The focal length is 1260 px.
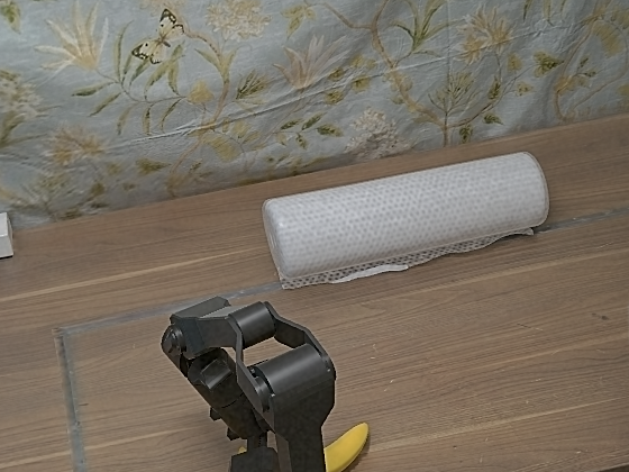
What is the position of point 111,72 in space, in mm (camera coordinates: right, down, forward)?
(-300, -242, 1851)

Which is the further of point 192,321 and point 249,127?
point 249,127

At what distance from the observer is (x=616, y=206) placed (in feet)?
6.665

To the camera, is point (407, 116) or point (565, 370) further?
point (407, 116)

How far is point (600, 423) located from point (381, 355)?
31.6 centimetres

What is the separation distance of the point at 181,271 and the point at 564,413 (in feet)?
2.073

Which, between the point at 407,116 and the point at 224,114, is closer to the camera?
the point at 224,114

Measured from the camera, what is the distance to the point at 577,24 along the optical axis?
6.967 ft

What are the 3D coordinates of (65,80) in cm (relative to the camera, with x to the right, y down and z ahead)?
(-36.4, -22.8, 182.6)

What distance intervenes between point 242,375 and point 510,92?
1.091 metres

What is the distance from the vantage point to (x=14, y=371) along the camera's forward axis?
180.9 centimetres

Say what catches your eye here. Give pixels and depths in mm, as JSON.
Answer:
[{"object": "white cylindrical roll", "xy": [313, 229], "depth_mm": 1868}, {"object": "yellow toy banana", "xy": [344, 447], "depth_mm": 1622}]

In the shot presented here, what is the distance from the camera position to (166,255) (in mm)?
1994

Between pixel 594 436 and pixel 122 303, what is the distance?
0.723 m

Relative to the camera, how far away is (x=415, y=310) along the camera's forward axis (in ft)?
6.123

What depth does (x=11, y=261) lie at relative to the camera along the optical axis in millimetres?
2004

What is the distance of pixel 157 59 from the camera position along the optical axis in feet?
6.154

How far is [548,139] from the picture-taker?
2181 millimetres
